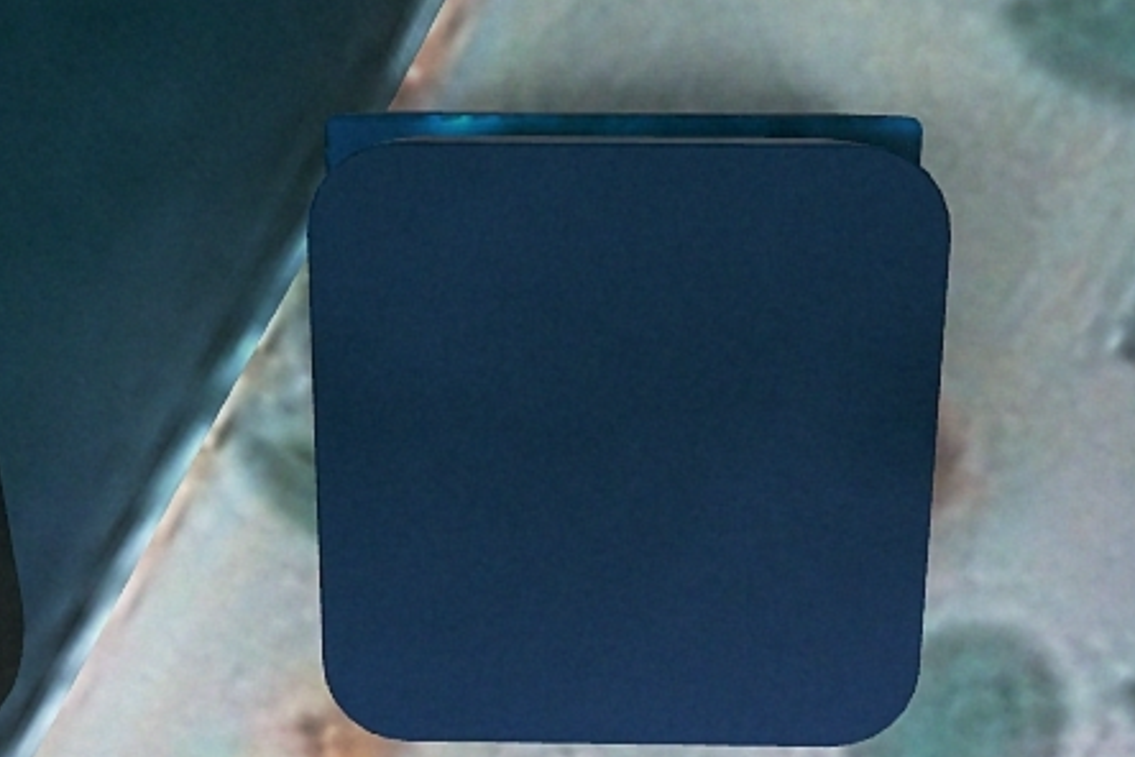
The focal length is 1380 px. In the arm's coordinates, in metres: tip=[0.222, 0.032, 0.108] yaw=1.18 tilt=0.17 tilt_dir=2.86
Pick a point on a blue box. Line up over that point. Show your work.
Blue box: at (504, 420)
Where the gripper would land: (583, 433)
Offset right in the image ≈ -0.008 m
Offset up in the image ≈ 0.001 m
Image right, in the arm's axes = (cos(yaw), sin(yaw)) = (cos(1.18), sin(1.18)) = (0.381, 0.925)
Image up, in the arm's axes = (-sin(yaw), cos(yaw)) = (-0.925, 0.381)
Move = offset right × image right + offset up × image up = -0.008 × (0.381, 0.925) + 0.001 × (-0.925, 0.381) = (-0.004, -0.007) m
Target = tip + move = (0.222, 0.032) + (-0.004, -0.007) = (0.218, 0.025) m
Length of the move = √((-0.004)² + (-0.007)²) = 0.008 m
Lined up to begin with (within 0.02 m)? 0.008 < 0.02, so yes
